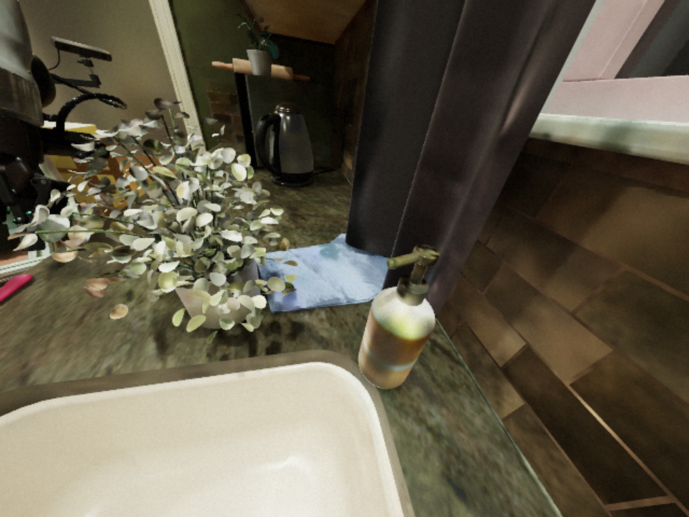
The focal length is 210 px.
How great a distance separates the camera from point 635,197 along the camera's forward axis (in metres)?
0.14

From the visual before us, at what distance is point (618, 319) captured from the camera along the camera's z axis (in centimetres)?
14.4

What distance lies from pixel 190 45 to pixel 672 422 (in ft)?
5.65

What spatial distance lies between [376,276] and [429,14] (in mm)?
346

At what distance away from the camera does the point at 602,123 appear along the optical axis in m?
0.14

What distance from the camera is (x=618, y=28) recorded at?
0.691 feet

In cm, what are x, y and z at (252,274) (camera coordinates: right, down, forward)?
(-12.1, 2.0, 27.8)

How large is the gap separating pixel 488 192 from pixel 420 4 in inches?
9.64

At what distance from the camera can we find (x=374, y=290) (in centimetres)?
36.7

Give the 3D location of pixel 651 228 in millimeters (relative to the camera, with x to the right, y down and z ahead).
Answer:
(187, -18, 129)

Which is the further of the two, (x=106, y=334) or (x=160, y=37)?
(x=160, y=37)

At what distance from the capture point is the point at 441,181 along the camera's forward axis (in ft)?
0.74

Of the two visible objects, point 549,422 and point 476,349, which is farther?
point 476,349

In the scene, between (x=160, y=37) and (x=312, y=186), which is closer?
(x=312, y=186)

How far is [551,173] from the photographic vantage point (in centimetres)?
18.0

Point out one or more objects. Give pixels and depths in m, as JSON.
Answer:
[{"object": "green plant", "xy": [261, 63], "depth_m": 0.727}, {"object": "hand soap bottle", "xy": [402, 324], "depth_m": 0.186}, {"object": "large pale plant", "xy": [211, 293], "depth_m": 0.243}, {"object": "pink plastic knife", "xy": [5, 289], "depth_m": 0.294}]

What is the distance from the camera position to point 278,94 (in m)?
0.77

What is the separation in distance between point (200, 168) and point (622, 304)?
39.8 centimetres
